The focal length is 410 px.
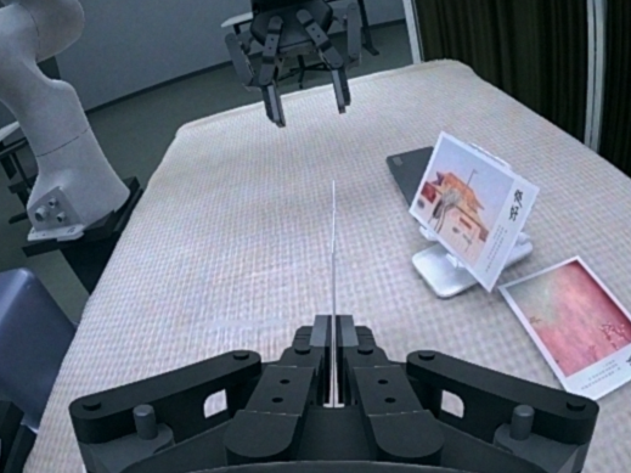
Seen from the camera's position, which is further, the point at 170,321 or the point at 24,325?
the point at 24,325

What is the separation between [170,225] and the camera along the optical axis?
0.588 metres

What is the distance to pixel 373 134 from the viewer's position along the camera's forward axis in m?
0.671

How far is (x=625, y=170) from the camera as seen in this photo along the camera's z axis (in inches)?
35.94

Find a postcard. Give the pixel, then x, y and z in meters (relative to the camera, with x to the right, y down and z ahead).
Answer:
[584, 334], at (0.212, 0.085, 0.276)

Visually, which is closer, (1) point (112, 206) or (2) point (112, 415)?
(2) point (112, 415)

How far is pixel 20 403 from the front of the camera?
45.4 cm

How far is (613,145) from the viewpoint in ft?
3.106

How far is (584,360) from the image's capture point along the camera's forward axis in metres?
0.259

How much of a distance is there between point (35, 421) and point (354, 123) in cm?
73.4

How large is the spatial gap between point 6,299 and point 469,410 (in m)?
0.631

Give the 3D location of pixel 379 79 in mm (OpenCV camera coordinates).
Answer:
(152, -369, 916)

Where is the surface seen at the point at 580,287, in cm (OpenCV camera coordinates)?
(23.3, 5.1, 31.2)

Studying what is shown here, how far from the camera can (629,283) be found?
297 mm

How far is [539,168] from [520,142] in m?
0.078

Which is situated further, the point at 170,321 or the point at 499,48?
the point at 499,48

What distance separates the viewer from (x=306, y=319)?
1.251 feet

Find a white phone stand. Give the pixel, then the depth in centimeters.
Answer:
(428, 264), 38.4 centimeters

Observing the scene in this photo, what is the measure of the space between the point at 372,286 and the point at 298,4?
0.284 m
